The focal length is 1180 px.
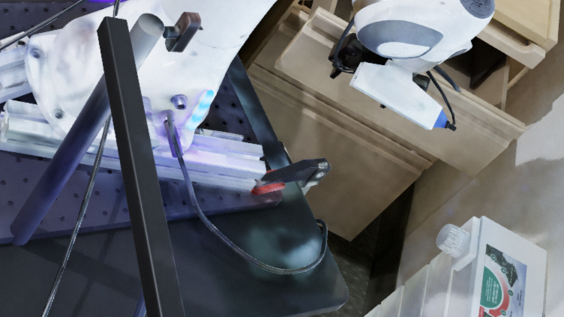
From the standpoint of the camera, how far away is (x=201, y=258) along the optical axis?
132.9cm

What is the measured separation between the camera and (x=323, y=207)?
7.582ft

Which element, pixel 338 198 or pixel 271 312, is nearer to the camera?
pixel 271 312

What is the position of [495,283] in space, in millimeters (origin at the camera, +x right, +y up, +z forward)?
(312, -183, 1733)

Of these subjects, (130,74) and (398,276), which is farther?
(398,276)

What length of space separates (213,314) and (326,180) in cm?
98.0

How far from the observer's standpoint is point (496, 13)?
75.28 inches

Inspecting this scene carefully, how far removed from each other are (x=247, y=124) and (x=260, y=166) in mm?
103

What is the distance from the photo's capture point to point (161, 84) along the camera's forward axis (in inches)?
49.37

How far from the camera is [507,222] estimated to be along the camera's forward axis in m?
2.020

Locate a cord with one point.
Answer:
[315, 263]

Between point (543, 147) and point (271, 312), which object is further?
point (543, 147)

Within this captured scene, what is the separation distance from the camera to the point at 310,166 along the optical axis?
1431 mm

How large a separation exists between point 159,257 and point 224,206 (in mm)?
544

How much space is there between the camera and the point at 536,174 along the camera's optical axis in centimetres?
200.9

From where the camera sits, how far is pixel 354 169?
2215 mm

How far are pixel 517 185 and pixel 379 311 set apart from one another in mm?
328

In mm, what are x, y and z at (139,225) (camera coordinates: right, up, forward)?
(-102, -48, 843)
